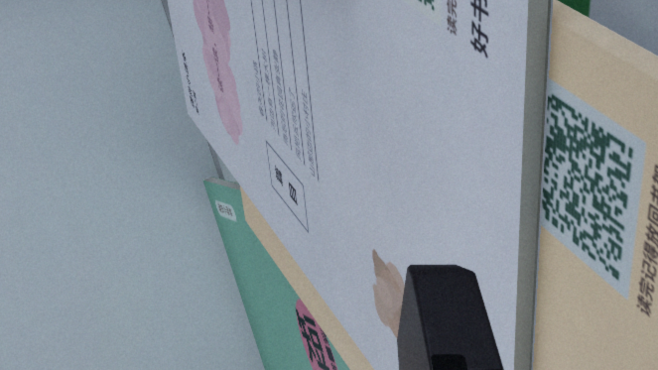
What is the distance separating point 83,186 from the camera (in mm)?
450

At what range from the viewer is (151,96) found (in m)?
0.460

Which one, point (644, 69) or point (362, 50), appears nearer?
point (644, 69)

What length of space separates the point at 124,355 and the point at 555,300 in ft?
1.025

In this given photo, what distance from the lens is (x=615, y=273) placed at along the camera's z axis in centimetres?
16.9

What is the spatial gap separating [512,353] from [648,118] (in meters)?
0.072

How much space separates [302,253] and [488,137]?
14.9 centimetres

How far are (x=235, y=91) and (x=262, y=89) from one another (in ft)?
0.106

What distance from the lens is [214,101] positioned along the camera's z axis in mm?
368

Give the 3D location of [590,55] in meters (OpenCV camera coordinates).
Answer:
(0.041, -0.020, 0.156)

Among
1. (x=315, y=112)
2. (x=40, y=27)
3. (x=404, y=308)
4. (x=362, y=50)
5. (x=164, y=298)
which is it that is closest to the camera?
(x=404, y=308)

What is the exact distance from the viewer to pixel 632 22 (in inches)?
6.49

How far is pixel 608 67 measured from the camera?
0.153m

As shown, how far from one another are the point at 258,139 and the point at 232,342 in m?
0.183

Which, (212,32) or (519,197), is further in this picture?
(212,32)

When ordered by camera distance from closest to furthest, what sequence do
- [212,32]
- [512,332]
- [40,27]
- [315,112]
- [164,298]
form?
1. [512,332]
2. [315,112]
3. [212,32]
4. [40,27]
5. [164,298]

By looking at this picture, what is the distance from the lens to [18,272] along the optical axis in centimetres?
44.1

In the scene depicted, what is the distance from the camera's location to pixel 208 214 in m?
0.475

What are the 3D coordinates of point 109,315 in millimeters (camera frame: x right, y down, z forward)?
(-104, 62, 459)

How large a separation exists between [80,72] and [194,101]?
7.6 cm

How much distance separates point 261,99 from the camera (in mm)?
311

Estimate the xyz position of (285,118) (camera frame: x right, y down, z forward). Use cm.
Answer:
(-1.3, -2.0, 29.4)

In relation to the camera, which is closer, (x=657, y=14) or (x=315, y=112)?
(x=657, y=14)
